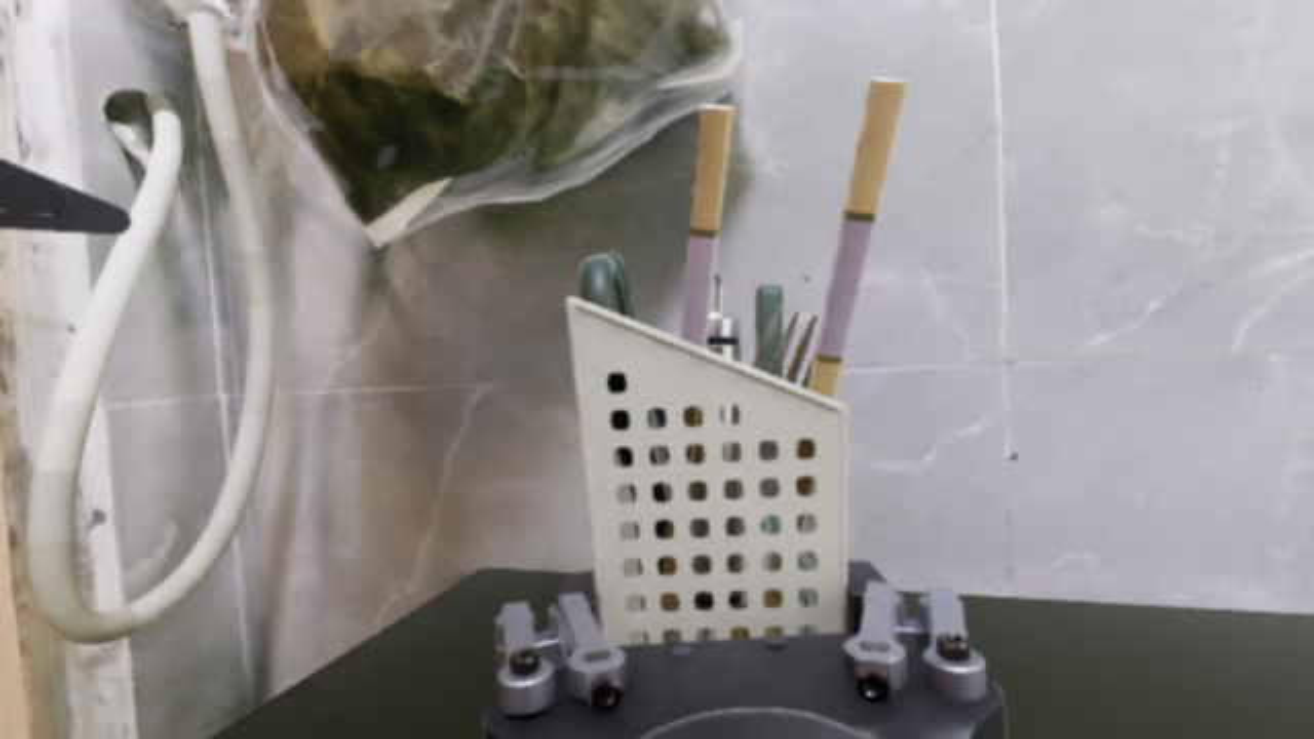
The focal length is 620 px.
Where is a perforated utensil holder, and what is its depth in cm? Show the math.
Position in the image: (604, 337)
Opposite edges: (583, 472), (847, 458)
Size in pixels = √((847 - 583)² + (472 - 458)²) = 264 px
Real size ≈ 7.2 cm
Depth = focal length × real size / size in pixels = 620 × 7.2 / 264 = 16.9 cm
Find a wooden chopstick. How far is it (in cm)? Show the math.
Position in the image: (709, 115)
Opposite edges: (691, 342), (716, 104)
Size in pixels = √((716 - 691)² + (342 - 104)²) = 239 px
Real size ≈ 6.0 cm
Depth = focal length × real size / size in pixels = 620 × 6.0 / 239 = 15.6 cm
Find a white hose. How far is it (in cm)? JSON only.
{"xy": [64, 423], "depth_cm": 32.5}
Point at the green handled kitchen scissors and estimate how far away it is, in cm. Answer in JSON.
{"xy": [606, 288], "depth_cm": 17.3}
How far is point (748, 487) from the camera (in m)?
0.169
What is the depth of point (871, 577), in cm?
17.4
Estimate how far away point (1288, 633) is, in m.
0.309
